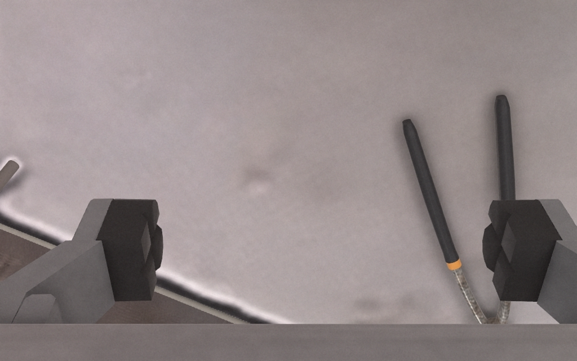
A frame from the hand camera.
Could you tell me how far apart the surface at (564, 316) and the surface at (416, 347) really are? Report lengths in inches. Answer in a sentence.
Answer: In the real scene, the surface at (564, 316) and the surface at (416, 347) are separated by 2.2 in, point to point.
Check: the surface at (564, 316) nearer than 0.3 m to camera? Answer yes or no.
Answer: yes
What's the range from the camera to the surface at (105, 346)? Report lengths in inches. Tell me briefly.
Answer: The surface at (105, 346) is at a depth of 3.6 in.
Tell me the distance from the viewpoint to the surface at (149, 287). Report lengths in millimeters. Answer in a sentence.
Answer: From the viewpoint of this photo, the surface at (149, 287) is 135 mm away.
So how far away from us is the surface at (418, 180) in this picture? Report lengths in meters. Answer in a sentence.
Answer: The surface at (418, 180) appears at a camera distance of 0.395 m.
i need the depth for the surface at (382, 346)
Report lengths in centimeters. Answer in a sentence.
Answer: Relative to the camera, the surface at (382, 346) sits at a depth of 9.2 cm.
